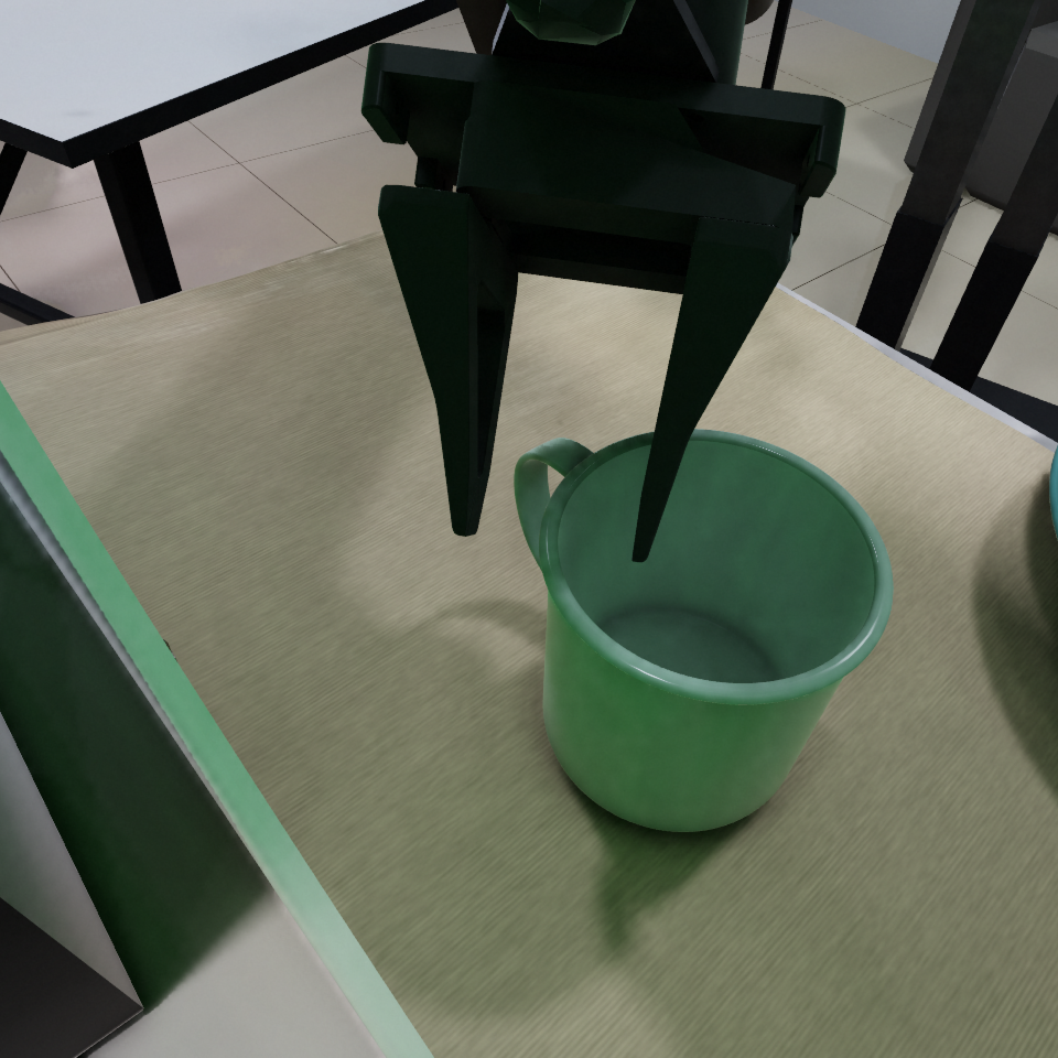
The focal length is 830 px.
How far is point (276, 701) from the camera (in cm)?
26.1
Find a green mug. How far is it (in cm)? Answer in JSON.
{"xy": [702, 681], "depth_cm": 18.0}
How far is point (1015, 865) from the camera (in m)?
0.246
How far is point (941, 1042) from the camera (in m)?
0.213
